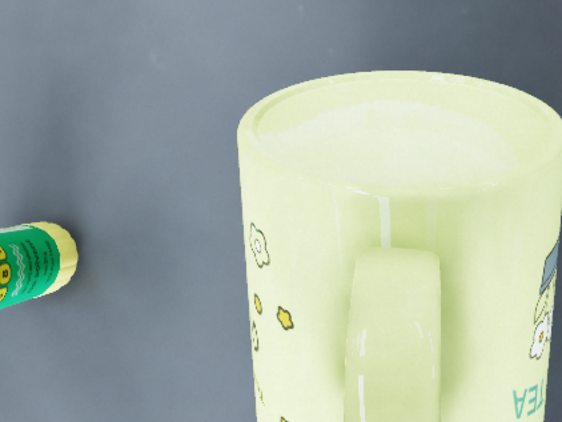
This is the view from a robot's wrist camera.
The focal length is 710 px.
**Question:** how far past the yellow-green cup at (418, 349) is the point at (273, 157), depth-wise
Report lengths in cm. Round it. Leave out the unit.
**Answer:** 3

**Question:** how far past the point at (408, 312) is the point at (147, 8), depth-wise
Report lengths in cm. Round it. Leave out the unit.
**Answer:** 18

**Question:** how far past the point at (409, 396) is the point at (116, 164), depth-wise
Report lengths in cm. Round it. Leave out the unit.
**Answer:** 19

**Question:** Has the point at (160, 32) got more than 40 centimeters of space between it and the camera? (yes/no)
**Answer:** No.

**Question:** Determine whether the point at (240, 333) is located at a distance greater than 50 centimeters from the camera. (yes/no)
**Answer:** No.

**Question:** Could you tell me how far apart the yellow-green cup at (418, 349) and the point at (273, 157) really are (cm)? Round it. Leave out the unit.
**Answer:** 5

**Question:** How far would I have to move to get from the point at (409, 396) to the point at (240, 333) in a straight line (cm)? Round it. Leave out the unit.
**Answer:** 19

